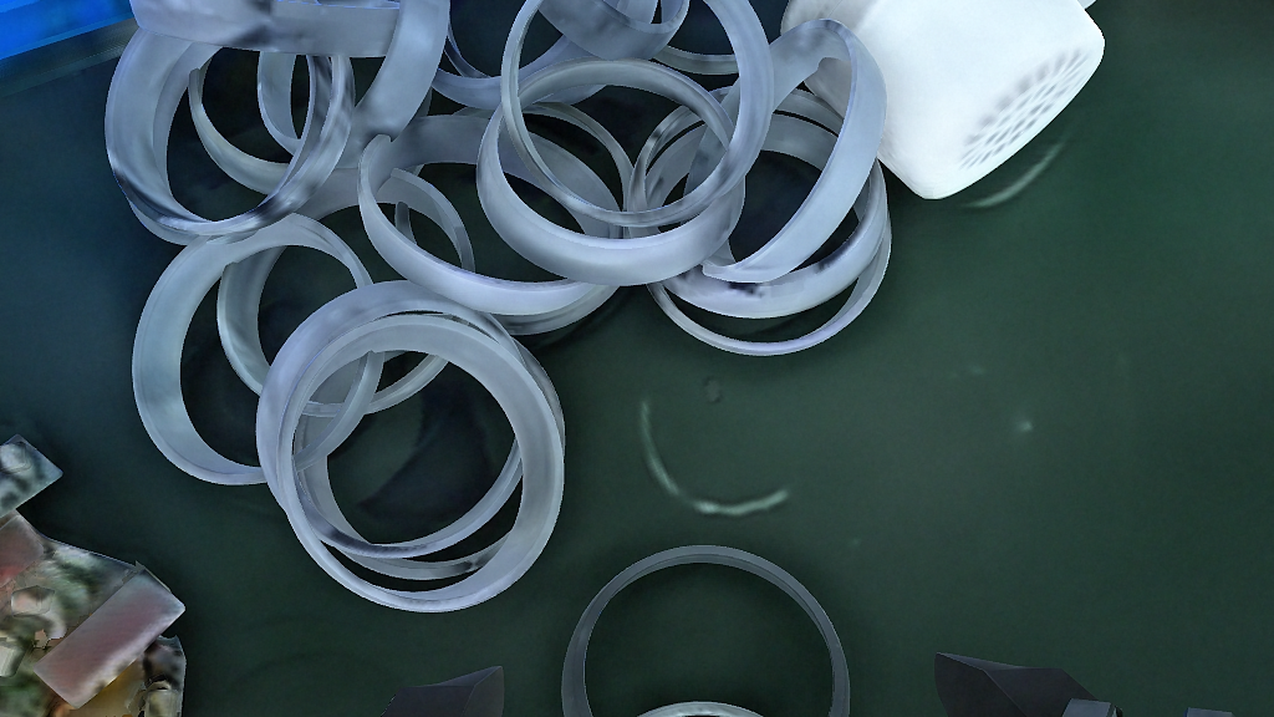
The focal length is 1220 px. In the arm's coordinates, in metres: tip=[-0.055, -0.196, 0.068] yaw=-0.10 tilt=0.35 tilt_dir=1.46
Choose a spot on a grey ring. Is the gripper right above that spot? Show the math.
Grey ring: pixel (579, 646)
Where the gripper would land: (705, 671)
Gap right in the image: about -0.028 m
Gap up in the image: about 0.005 m
Image right, in the arm's axes = (cos(yaw), sin(yaw)) = (cos(-0.10), sin(-0.10)) = (0.995, -0.100)
Image up, in the arm's axes = (-sin(yaw), cos(yaw)) = (0.100, 0.995)
Move = gap right * image right + gap up * image up = -0.028 * (0.995, -0.100) + 0.005 * (0.100, 0.995) = (-0.027, 0.008) m
New position = tip + move = (-0.055, -0.196) + (-0.027, 0.008) = (-0.082, -0.188) m
Distance to move = sqrt((-0.027)^2 + 0.008^2) = 0.028 m
Lined up (within 0.02 m)? 0.028 >= 0.02, so no
